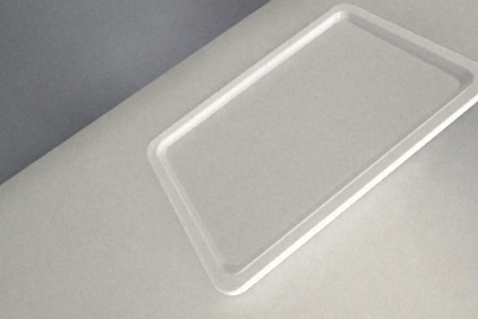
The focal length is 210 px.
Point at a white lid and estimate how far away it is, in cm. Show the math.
Position in the image: (234, 146)
Endpoints: (184, 227), (418, 36)
Size in the image = √((418 − 184)² + (227 − 36)²) = 302 px
Real size ≈ 32.2 cm
Depth = focal length × real size / size in the image = 210 × 32.2 / 302 = 22.4 cm
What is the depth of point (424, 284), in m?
0.160
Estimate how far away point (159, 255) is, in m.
0.215
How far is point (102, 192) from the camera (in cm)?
26.2
